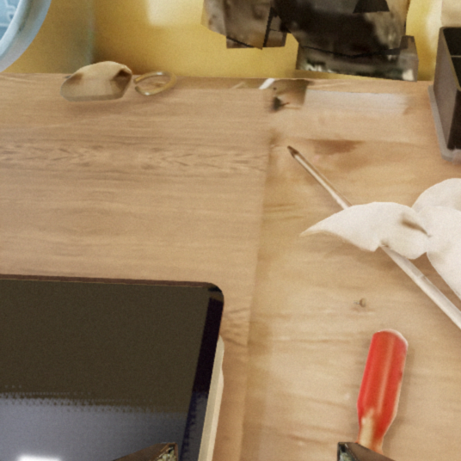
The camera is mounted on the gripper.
Query: Does reaching the red screwdriver at (373,399) mean moving the hand left or right? Format: JSON
Result: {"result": "right"}
Query: How far does the thin open ring at (162,88) sit from the gripper fingertips, in millimetres? Format: JSON
Result: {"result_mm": 308}
Query: Hey, is the surface at (3,294) within 56mm of your fingertips right now? Format: JSON
Result: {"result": false}
